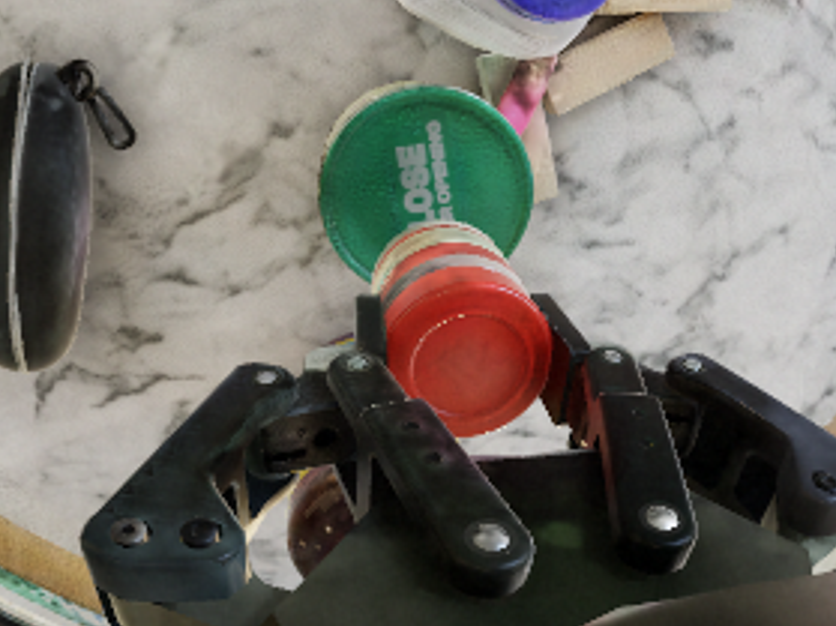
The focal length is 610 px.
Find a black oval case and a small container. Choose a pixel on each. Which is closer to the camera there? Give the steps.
Black oval case: pixel (28, 223), depth ≈ 23.3 cm
Small container: pixel (468, 250), depth ≈ 16.0 cm
Compare the depths: 16.0 < 23.3
Answer: small container
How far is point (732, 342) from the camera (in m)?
0.340
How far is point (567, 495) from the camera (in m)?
0.086
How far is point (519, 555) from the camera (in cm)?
6.7
